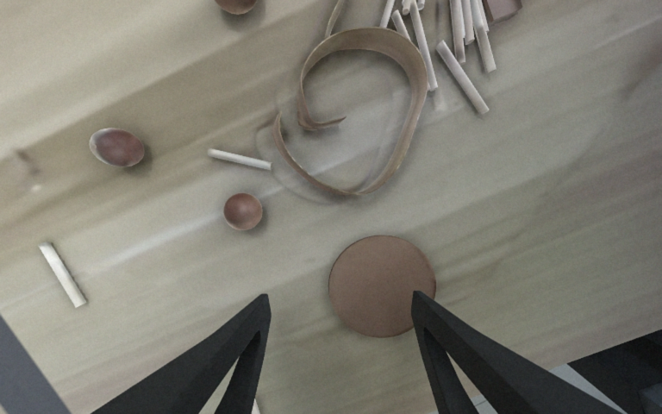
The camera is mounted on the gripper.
closer one? the plain brown disc / the off-white stick at pixel x=444, y=53
The off-white stick is the nearer one.
Quick check: width of the brown ball at pixel x=240, y=204 in inches?
0.9 inches
What's the as-the-crow-flies distance from the brown ball at pixel x=240, y=204 to the plain brown disc at pixel x=371, y=303 in inches?
Roughly 4.3 inches in a straight line.
